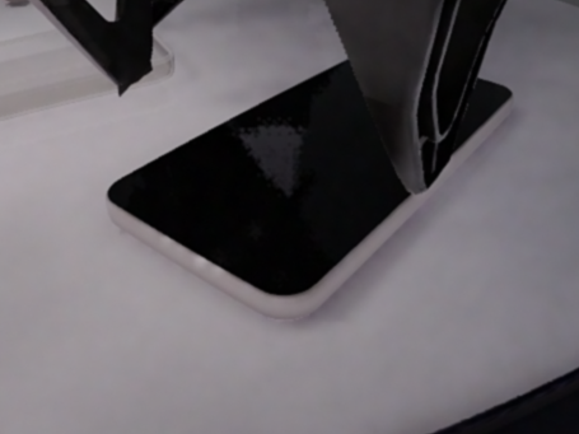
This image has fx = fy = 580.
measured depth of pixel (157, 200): 6.0 inches.
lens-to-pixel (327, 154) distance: 6.7 inches.
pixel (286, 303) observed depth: 4.9 inches.
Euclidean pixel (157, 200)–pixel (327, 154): 2.1 inches.
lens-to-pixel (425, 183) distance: 4.6 inches.
